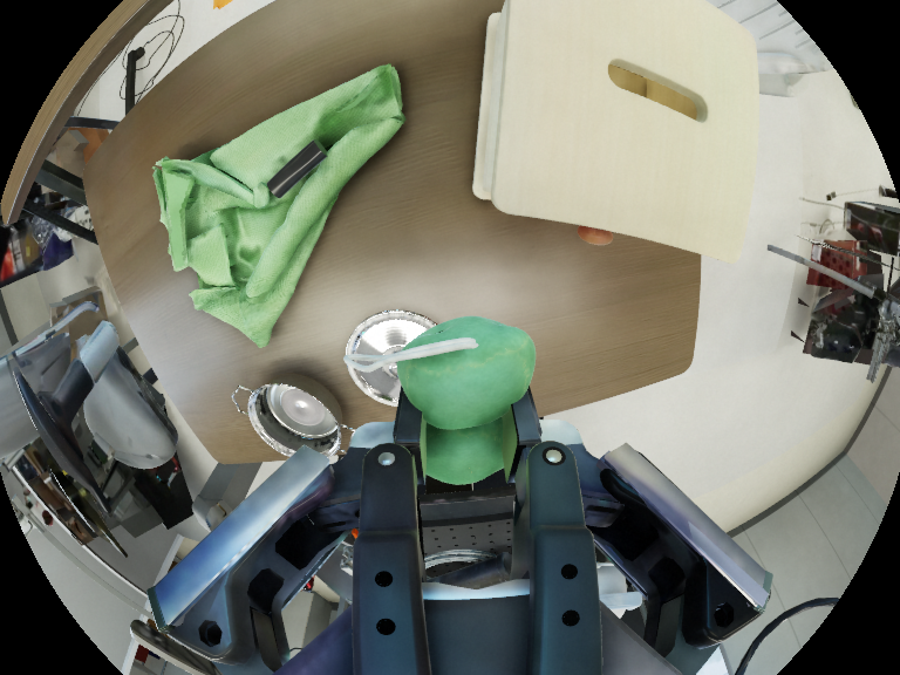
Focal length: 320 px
### From the tips of the fingers, how far forward along the approach axis is the wooden box @ 558,72?
4.7 centimetres

### The green cloth @ 275,192: nearer than 38 centimetres to the end effector's fingertips? Return a boolean.
True

### L/R offset to the silver pot @ 316,416 from the tips?
Left: 14.2 centimetres

### how far is the silver pot @ 316,416 in front of gripper along the direction its pointing
12.7 centimetres

### How big is the sideways gap from the hand to the wooden box @ 558,72, and which way?
Right: 3.9 centimetres

